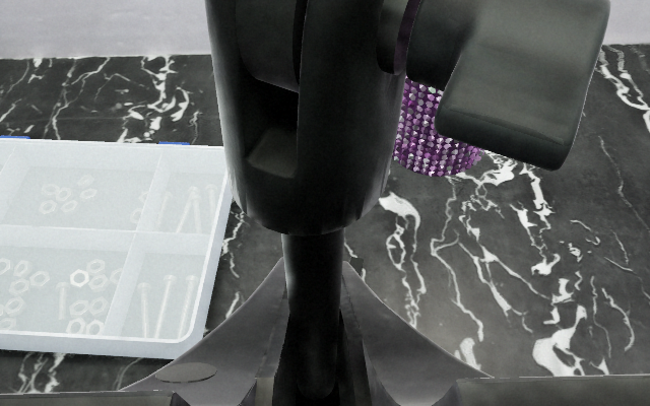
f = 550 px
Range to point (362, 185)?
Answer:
6.1 cm
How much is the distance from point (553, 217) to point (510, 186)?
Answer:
3.7 cm
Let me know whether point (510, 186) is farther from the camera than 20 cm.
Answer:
yes
